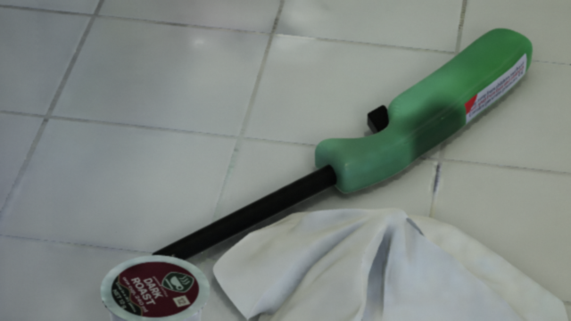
The distance between the lens and point [551, 316] is 930 mm.
The depth of point [452, 234] is 973 mm.
The z-distance from the camera to point [144, 275] is 880 mm.
